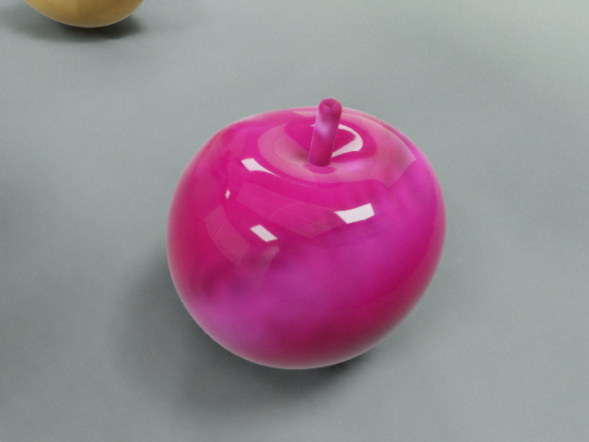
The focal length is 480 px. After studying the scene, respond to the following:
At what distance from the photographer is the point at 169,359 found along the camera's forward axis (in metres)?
0.150

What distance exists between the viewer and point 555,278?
7.79 inches

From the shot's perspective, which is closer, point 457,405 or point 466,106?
point 457,405

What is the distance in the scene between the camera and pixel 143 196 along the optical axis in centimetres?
20.1

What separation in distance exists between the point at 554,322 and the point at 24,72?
0.282 m

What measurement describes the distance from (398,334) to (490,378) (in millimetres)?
33

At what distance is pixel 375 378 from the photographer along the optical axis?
0.507 ft

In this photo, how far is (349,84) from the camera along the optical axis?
296 millimetres

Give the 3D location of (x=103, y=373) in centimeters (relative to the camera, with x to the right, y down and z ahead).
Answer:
(-5.7, 4.6, 14.4)

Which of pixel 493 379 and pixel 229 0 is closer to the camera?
pixel 493 379

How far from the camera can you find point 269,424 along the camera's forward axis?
0.139 metres

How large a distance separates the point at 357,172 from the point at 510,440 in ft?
0.318

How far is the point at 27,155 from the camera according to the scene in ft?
0.690

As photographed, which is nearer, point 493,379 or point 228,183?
point 228,183

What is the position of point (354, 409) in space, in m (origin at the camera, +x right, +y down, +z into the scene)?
(0.018, 0.057, 0.146)

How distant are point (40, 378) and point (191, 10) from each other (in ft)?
0.937

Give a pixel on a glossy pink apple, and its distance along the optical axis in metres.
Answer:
(306, 215), 0.108 metres

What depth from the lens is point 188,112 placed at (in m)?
0.251
